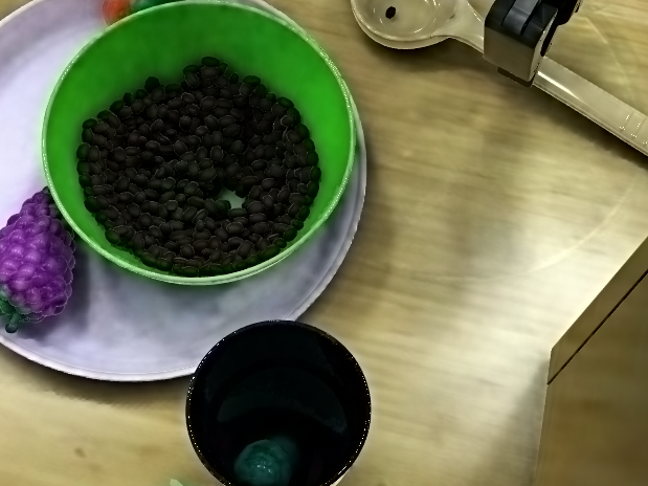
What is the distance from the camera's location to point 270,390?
0.54 meters

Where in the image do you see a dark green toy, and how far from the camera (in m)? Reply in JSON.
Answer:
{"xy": [293, 443], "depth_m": 0.529}

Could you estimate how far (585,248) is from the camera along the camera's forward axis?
24.85 inches

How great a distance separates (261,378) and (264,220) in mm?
115

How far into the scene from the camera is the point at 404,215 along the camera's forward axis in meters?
0.64

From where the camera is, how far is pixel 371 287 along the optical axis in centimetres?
62.1

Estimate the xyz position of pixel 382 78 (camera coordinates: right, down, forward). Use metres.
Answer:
(0.035, -0.097, 0.669)

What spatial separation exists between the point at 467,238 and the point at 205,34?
183 millimetres

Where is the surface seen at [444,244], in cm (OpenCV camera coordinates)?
(6.8, 0.1, 63.1)

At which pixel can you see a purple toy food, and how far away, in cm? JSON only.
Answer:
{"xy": [32, 246], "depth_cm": 58.2}

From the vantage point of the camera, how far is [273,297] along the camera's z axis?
61.5 cm

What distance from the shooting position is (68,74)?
589 millimetres

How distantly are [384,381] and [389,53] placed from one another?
0.20m

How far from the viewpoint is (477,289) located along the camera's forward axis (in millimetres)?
621

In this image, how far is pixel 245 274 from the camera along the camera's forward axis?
548mm

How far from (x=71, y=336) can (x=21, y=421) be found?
0.169ft

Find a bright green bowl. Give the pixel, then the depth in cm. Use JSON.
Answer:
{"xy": [172, 110], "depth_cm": 63.3}
